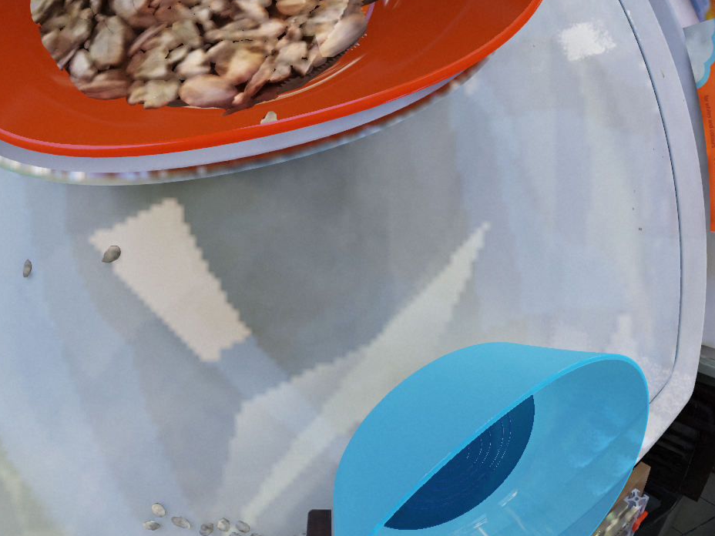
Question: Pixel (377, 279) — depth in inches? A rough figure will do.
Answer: 4

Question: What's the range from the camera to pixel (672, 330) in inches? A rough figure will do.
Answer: 8

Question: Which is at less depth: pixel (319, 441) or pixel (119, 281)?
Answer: pixel (119, 281)

